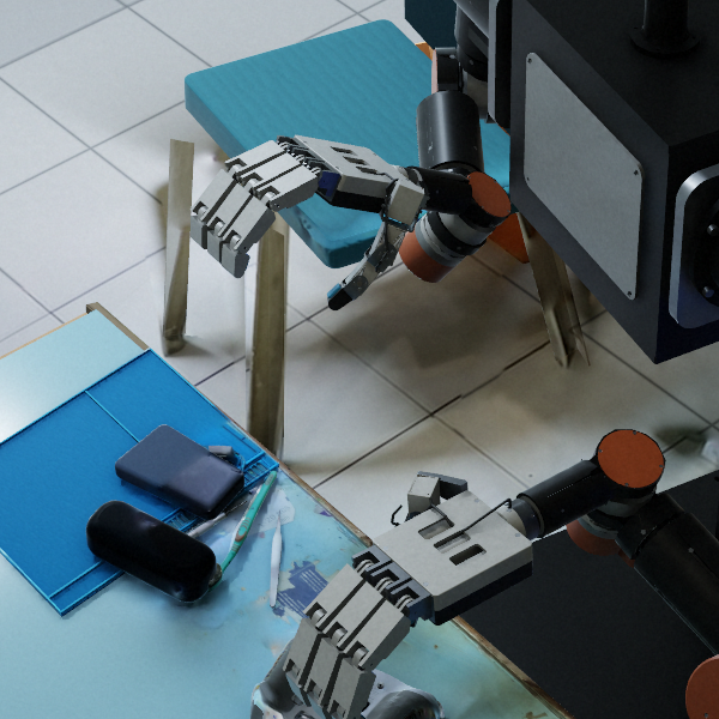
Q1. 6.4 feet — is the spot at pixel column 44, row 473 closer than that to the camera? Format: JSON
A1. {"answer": false}

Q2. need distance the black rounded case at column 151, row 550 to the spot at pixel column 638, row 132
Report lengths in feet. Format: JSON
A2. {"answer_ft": 2.1}

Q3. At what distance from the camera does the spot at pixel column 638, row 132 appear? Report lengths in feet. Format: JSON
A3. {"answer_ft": 8.7}

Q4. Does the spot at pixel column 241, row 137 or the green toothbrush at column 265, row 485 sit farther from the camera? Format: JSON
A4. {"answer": "spot at pixel column 241, row 137"}

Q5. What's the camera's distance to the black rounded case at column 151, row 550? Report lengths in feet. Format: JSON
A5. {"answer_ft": 9.2}

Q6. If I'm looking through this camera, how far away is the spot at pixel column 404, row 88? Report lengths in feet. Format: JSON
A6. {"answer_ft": 13.6}

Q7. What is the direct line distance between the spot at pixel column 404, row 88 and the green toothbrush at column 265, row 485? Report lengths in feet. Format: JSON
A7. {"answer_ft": 4.4}

